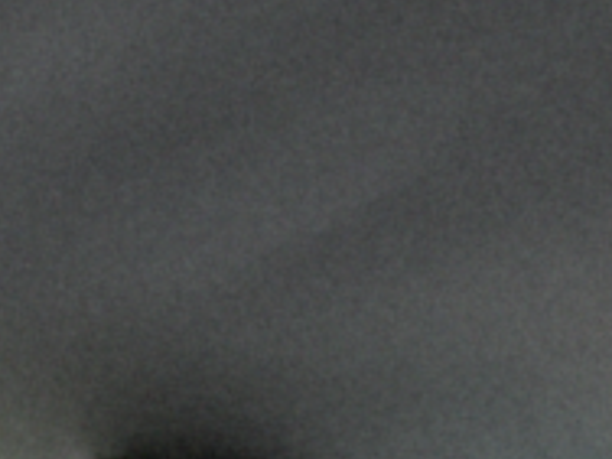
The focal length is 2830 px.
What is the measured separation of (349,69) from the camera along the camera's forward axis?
69.5 cm

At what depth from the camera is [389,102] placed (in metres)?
0.693

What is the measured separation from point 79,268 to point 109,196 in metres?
0.020

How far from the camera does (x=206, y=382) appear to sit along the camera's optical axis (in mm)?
646

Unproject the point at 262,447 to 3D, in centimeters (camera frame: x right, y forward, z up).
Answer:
(-1.0, 64.1, -4.9)

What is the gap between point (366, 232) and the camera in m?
0.674

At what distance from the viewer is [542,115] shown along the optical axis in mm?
699

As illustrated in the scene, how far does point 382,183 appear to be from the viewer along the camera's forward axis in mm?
681

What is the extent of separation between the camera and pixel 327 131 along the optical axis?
685 millimetres

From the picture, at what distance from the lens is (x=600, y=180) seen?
27.29 inches

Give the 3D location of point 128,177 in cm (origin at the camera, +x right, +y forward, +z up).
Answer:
(-4.2, 66.8, 1.2)

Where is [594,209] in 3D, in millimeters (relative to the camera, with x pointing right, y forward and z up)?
(70, 689, 5)

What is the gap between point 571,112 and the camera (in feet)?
2.299
